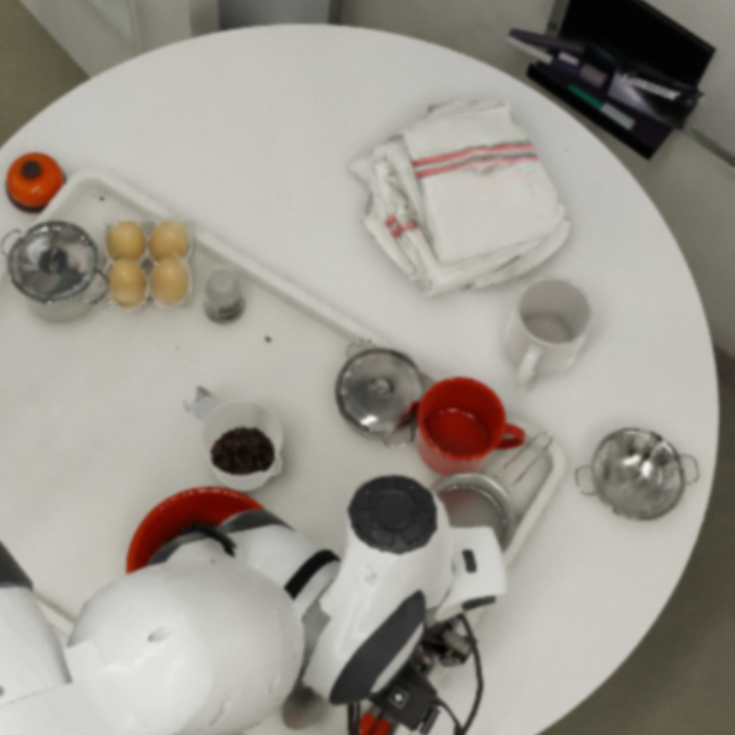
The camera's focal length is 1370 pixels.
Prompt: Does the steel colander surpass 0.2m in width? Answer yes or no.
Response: no

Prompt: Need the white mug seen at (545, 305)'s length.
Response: The longest measurement of the white mug seen at (545, 305) is around 0.13m.

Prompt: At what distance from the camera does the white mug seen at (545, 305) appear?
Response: The range from the camera to the white mug seen at (545, 305) is 1.53m.

